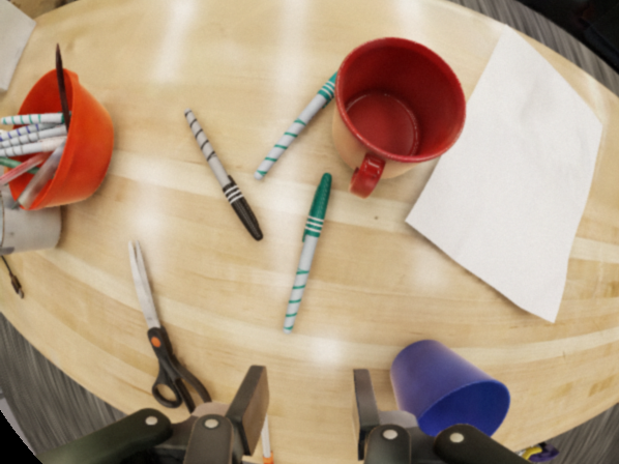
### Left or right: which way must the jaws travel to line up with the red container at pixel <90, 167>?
I'd say left.

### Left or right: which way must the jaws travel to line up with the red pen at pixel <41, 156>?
I'd say left.

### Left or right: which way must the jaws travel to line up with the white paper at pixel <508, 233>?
I'd say right.

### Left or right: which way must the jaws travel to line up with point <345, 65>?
I'd say right.

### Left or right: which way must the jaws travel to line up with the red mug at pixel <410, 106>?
I'd say right.

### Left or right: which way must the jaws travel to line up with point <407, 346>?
I'd say right.

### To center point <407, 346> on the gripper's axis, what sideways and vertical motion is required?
You'd move 7.8 cm right and 4.9 cm down.

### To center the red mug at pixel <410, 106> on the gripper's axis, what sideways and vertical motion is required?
Move 8.0 cm right and 16.9 cm up.

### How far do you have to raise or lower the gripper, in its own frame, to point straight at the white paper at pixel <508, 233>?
You'd move 5.2 cm up.

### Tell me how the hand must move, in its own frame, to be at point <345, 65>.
The gripper should go 1.8 cm right, 16.5 cm up and 4.7 cm forward.

